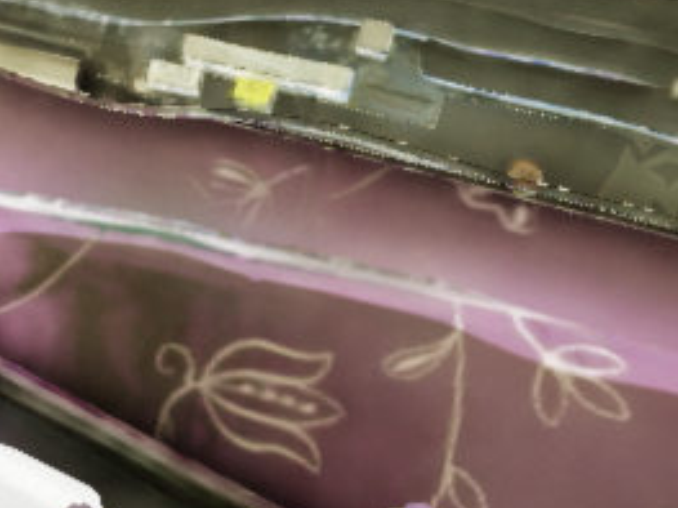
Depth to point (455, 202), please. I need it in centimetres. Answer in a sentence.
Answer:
In this image, the depth of point (455, 202) is roughly 21.7 cm.
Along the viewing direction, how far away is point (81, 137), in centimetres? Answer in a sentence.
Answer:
The distance from the camera to point (81, 137) is 23.7 cm.
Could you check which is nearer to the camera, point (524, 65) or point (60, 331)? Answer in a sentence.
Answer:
Of the two, point (524, 65) and point (60, 331), the one nearest the camera is point (524, 65).
